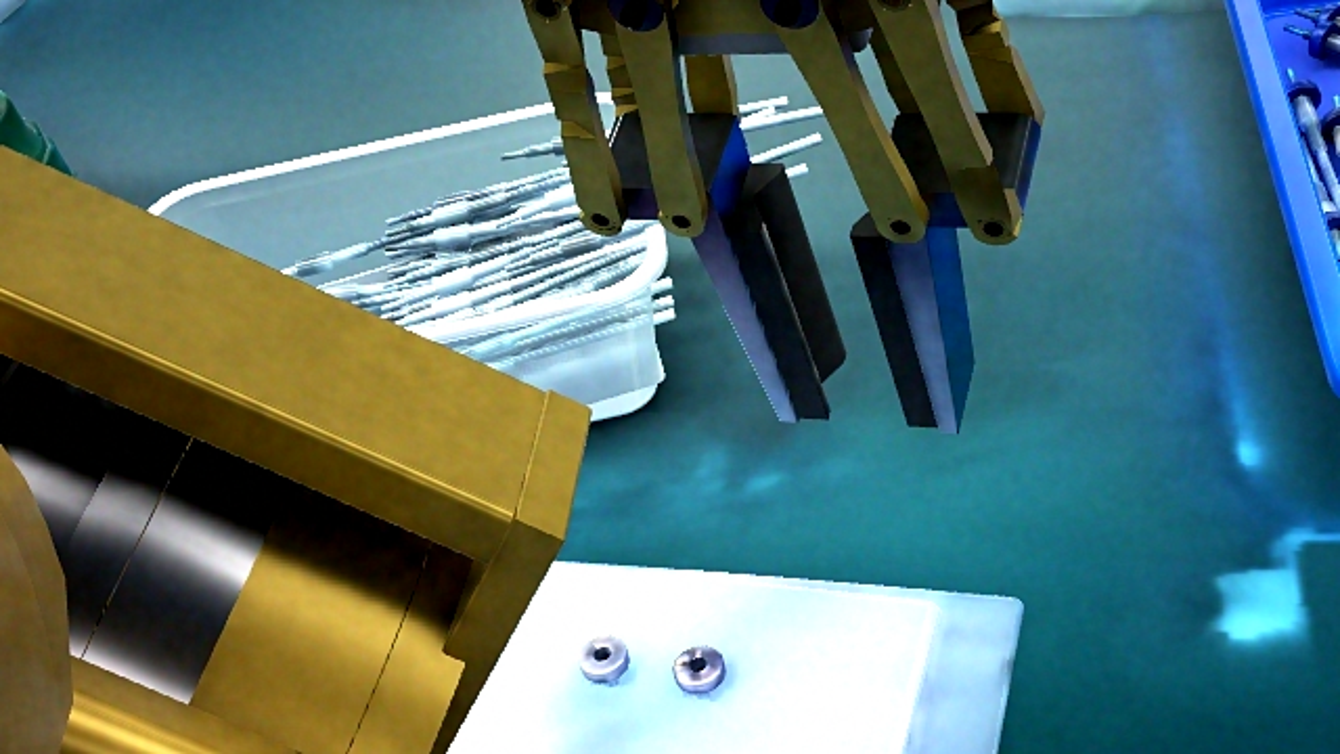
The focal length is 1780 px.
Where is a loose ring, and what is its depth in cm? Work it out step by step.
Position in the image: (702, 681)
Opposite edges: (674, 676), (724, 663)
Apparent span = √((724 − 674)² + (676 − 663)²) = 52 px
Real span ≈ 1.4 cm
Depth = focal length × real span / apparent span = 1780 × 1.4 / 52 = 47.9 cm
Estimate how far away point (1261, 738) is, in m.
0.453
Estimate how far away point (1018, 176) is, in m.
0.344
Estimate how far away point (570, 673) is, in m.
0.510
